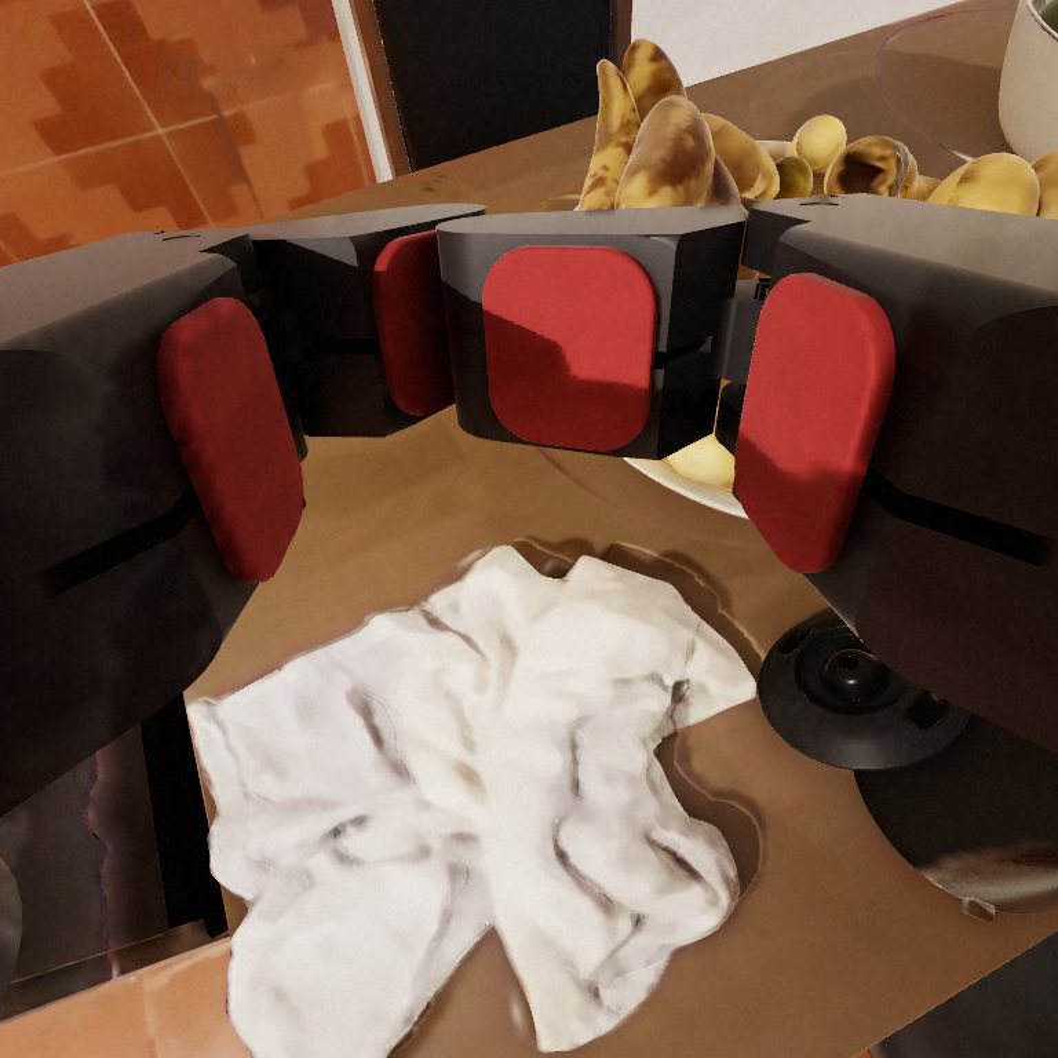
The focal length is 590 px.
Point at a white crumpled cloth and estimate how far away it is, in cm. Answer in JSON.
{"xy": [393, 783], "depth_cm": 27.2}
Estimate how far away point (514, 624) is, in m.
0.299
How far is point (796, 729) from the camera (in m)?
0.266
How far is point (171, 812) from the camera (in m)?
0.525
